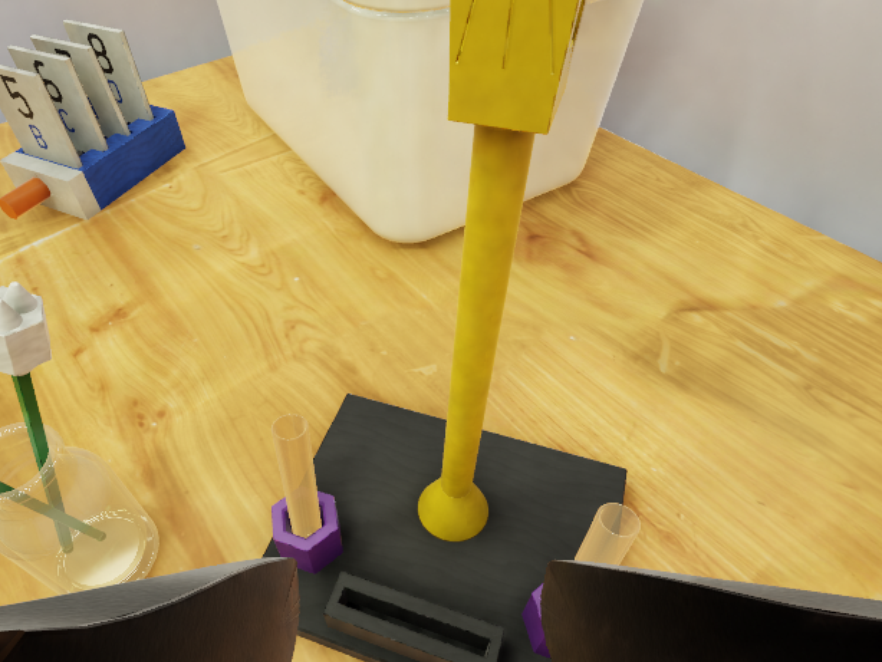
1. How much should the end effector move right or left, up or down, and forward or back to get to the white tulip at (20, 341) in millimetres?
Left by 108 millimeters, up by 3 millimeters, forward by 77 millimeters.
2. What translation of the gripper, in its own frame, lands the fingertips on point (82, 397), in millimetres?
Left by 179 millimeters, down by 91 millimeters, forward by 211 millimeters.
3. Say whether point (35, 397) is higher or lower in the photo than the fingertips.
Higher.
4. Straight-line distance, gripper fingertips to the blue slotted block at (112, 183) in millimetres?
About 448 millimeters.
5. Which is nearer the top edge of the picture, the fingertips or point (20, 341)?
Point (20, 341).
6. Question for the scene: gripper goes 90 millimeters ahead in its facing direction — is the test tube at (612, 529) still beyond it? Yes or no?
No.
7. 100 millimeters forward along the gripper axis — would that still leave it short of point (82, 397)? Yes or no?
Yes.
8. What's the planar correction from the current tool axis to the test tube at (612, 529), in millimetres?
Right by 65 millimeters, down by 58 millimeters.
